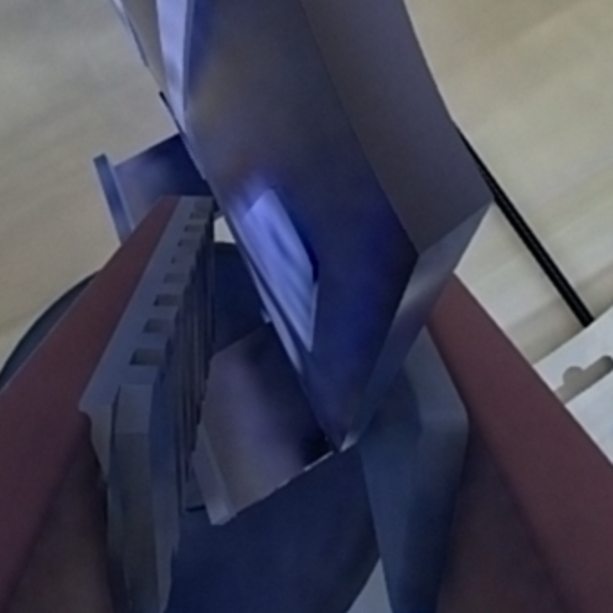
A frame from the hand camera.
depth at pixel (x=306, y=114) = 0.8 in
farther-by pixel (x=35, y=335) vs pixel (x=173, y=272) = 3.2 in
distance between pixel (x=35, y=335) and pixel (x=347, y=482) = 3.0 in
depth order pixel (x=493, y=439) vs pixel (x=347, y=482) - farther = Pixel (x=347, y=482)
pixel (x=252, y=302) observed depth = 5.3 in
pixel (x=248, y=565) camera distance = 4.5 in
